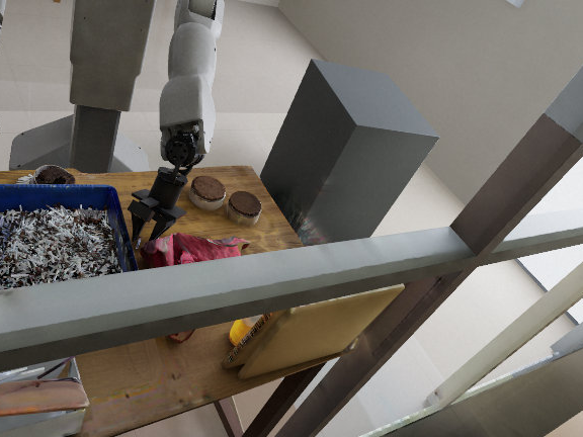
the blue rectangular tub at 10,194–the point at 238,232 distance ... 48.4 cm.
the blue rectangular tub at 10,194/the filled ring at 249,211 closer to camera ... The blue rectangular tub.
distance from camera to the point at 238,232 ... 115.6 cm.
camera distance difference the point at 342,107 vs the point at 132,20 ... 84.7 cm.
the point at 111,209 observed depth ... 98.3 cm.
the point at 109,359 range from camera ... 81.1 cm.
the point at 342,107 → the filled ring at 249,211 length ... 104.6 cm.
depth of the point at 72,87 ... 129.0 cm.
